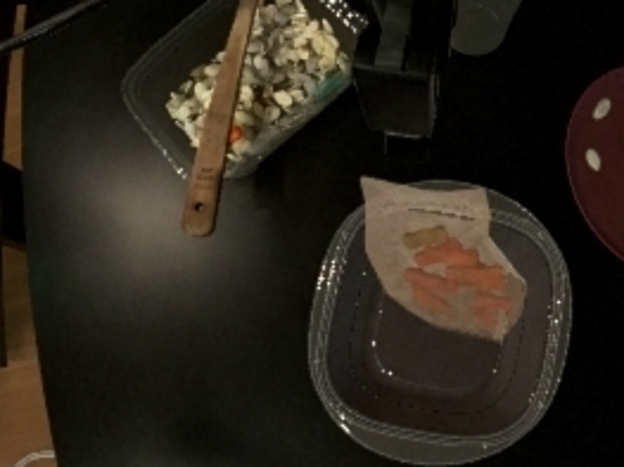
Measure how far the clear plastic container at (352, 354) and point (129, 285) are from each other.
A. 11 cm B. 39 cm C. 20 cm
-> C. 20 cm
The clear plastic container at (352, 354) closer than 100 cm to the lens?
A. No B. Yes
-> B. Yes
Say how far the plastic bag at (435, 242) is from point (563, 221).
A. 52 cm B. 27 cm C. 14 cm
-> C. 14 cm
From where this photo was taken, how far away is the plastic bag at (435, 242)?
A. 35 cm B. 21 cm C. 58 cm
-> A. 35 cm
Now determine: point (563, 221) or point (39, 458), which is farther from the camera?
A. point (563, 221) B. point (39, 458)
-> B. point (39, 458)
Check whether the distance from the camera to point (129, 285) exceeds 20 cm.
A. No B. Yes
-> B. Yes
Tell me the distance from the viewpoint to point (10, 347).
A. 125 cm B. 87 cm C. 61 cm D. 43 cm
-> A. 125 cm
